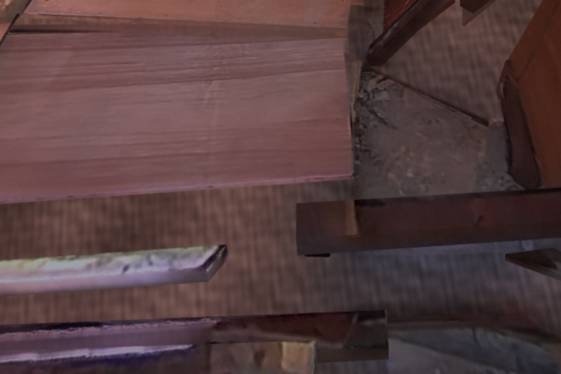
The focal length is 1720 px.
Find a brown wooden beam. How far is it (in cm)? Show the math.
Pixel: (503, 213)
Opposite edges: (474, 192), (477, 243)
Apparent size = √((477 − 474)² + (243 − 192)²) = 51 px
Physical size ≈ 9.3 cm
Distance = focal length × physical size / apparent size = 1720 × 9.3 / 51 = 313.6 cm
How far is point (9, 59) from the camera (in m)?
3.438
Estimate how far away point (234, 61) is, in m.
3.408
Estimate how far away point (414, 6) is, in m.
3.488
